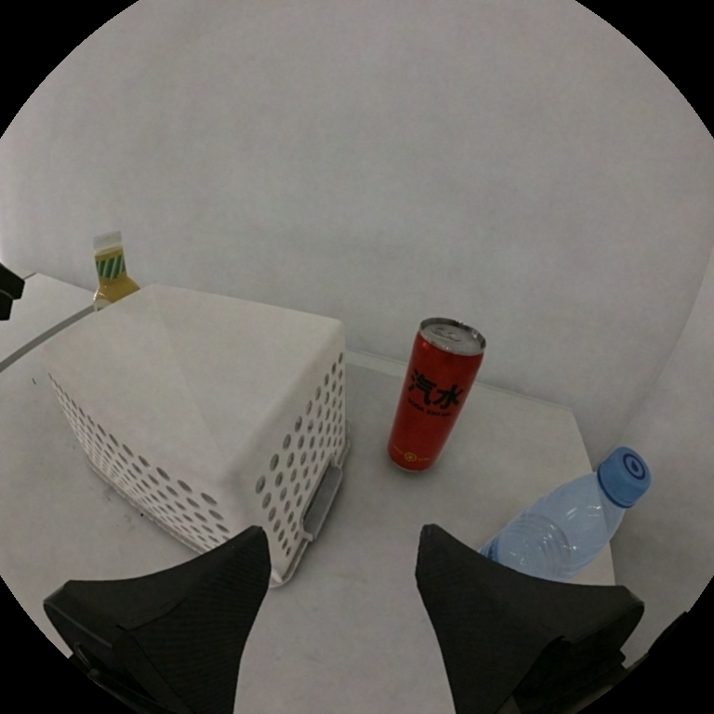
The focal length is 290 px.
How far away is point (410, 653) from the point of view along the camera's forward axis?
4.97 inches

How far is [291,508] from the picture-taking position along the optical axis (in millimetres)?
167

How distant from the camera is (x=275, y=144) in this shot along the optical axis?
0.321m

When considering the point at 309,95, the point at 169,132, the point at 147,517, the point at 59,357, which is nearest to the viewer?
the point at 59,357

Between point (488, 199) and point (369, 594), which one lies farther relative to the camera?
point (488, 199)

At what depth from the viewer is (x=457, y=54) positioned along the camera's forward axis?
0.634ft

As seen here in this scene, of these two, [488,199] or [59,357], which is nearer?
[59,357]

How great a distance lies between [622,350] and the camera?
0.305 meters

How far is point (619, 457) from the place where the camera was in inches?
3.74

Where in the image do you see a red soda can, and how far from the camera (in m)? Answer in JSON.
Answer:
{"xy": [445, 395], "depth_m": 0.210}

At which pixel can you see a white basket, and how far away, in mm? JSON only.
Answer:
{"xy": [227, 412], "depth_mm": 125}

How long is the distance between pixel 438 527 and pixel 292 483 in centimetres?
11.1

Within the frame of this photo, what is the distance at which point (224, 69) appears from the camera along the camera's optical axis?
260 mm

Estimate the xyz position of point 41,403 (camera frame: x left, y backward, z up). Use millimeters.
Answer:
(474, -240, -69)

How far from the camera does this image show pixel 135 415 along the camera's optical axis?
0.111m

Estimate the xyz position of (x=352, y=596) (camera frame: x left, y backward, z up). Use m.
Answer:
(0.003, -0.166, -0.182)

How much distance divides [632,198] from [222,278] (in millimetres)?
651

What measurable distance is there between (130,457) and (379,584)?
0.648 ft

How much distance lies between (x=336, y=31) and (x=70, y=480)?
0.636m
